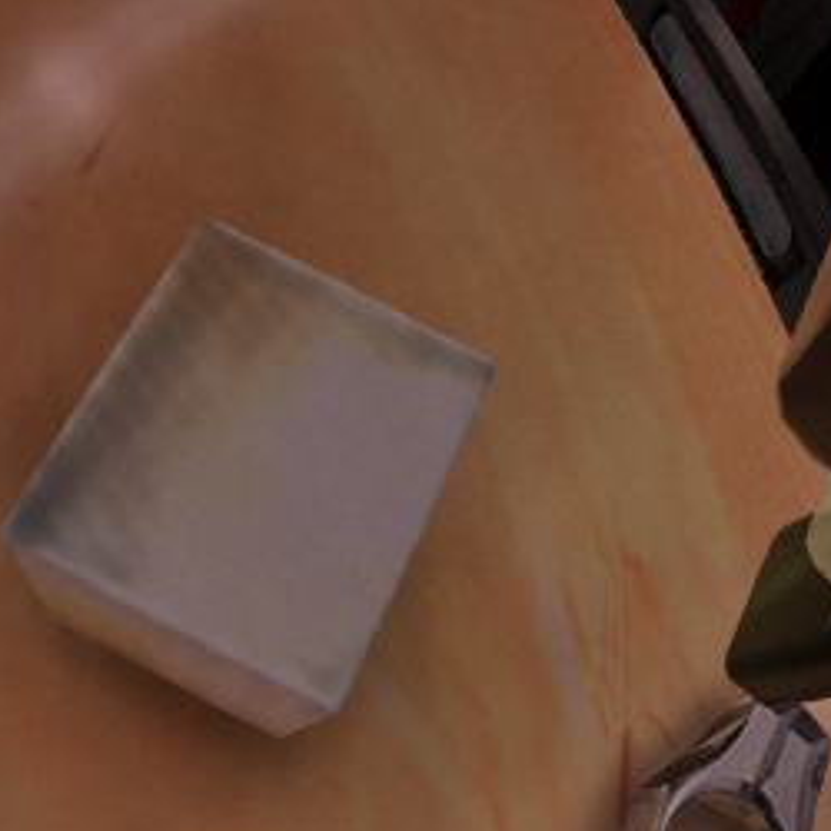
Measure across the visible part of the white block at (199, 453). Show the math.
Real span ~ 3.9 cm
Edges: (83, 396), (408, 558)
Apparent span = sqrt((408 - 83)**2 + (558 - 396)**2) = 363 px
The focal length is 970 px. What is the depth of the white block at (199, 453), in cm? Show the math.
Distance from the camera = focal length * real span / apparent span = 970 * 3.9 / 363 = 10.4 cm
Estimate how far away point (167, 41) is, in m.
0.18
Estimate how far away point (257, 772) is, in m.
0.14
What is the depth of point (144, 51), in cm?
18.3
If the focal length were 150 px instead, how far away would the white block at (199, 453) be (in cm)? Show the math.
Distance from the camera = focal length * real span / apparent span = 150 * 3.9 / 363 = 1.6 cm
